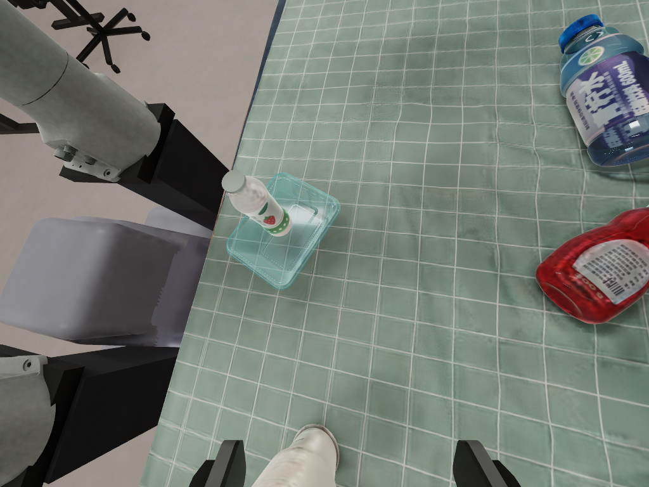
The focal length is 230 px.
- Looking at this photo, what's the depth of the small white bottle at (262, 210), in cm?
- 23.4 cm from the camera.
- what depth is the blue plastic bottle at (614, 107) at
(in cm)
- Close to 26.7 cm.
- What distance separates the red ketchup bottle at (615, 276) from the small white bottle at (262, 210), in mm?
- About 363 mm apart.
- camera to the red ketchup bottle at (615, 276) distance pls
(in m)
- Somewhere near 0.235 m.
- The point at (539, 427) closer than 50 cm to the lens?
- yes
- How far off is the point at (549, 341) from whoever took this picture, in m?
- Its depth is about 0.268 m.
